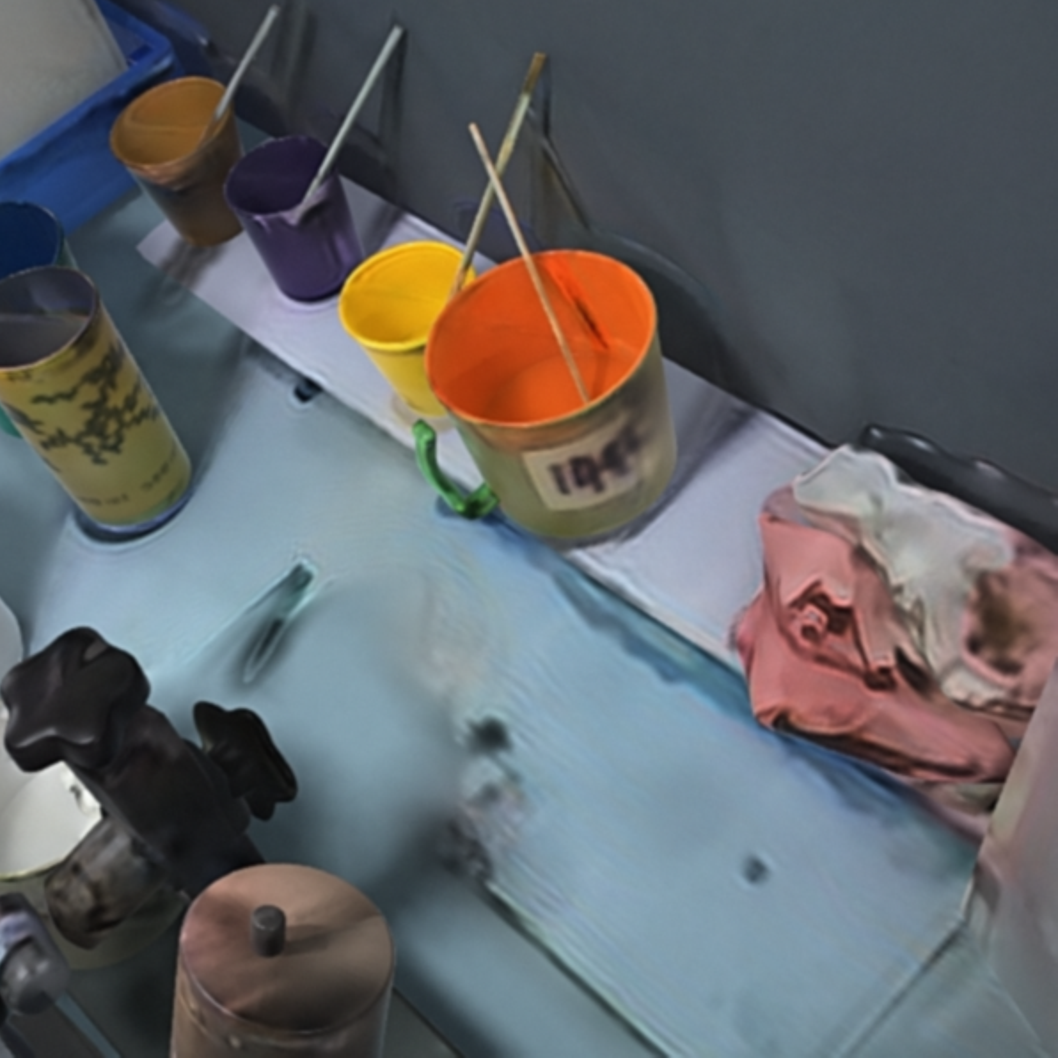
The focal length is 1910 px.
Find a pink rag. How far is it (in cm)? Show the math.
Location: (923, 599)
Endpoints: (849, 756), (940, 492)
Size in the image = √((940 − 849)² + (756 − 492)²) = 279 px
Real size ≈ 10.4 cm
Depth = focal length × real size ÷ size in the image = 1910 × 10.4 ÷ 279 = 71.2 cm
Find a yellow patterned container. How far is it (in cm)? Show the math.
Location: (55, 363)
Endpoints: (25, 439), (131, 356)
Size in the image = √((131 − 25)² + (439 − 356)²) = 135 px
Real size ≈ 6.1 cm
Depth = focal length × real size ÷ size in the image = 1910 × 6.1 ÷ 135 = 86.3 cm
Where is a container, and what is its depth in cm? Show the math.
Location: (513, 409)
Endpoints: (517, 257), (559, 537)
Size in the image = √((559 − 517)² + (537 − 257)²) = 283 px
Real size ≈ 12.3 cm
Depth = focal length × real size ÷ size in the image = 1910 × 12.3 ÷ 283 = 83.0 cm
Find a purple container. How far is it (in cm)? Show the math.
Location: (315, 228)
Endpoints: (262, 144), (337, 292)
Size in the image = √((337 − 262)² + (292 − 144)²) = 166 px
Real size ≈ 8.4 cm
Depth = focal length × real size ÷ size in the image = 1910 × 8.4 ÷ 166 = 96.7 cm
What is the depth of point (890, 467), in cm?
73.6
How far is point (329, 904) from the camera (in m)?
0.496
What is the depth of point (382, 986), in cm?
47.7
